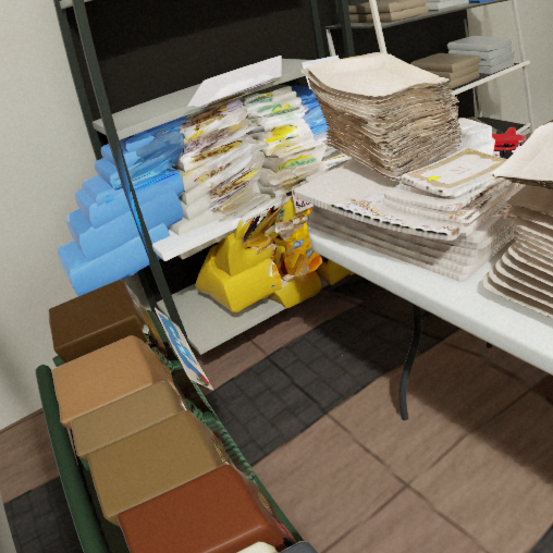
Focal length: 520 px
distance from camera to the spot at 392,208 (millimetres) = 1064
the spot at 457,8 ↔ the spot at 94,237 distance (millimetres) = 1834
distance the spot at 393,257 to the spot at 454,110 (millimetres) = 379
